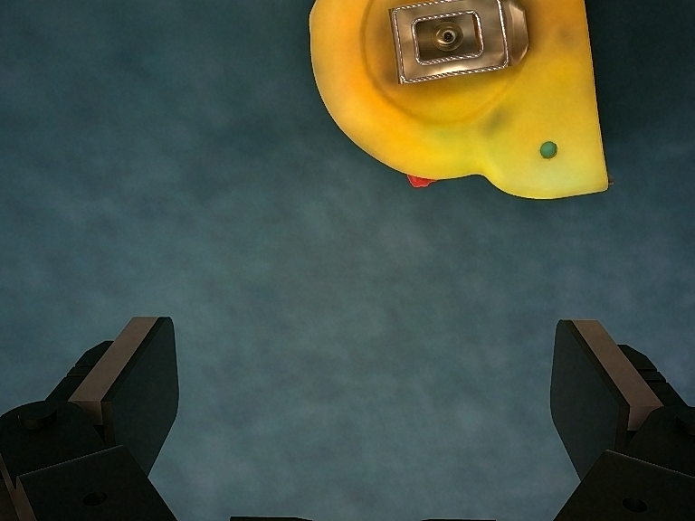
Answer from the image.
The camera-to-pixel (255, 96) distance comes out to 21.5 cm.
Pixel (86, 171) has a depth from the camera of 22.4 cm.
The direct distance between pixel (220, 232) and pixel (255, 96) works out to 4.2 cm.
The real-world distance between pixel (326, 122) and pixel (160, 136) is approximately 4.8 cm.
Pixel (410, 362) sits 24.0 cm from the camera.
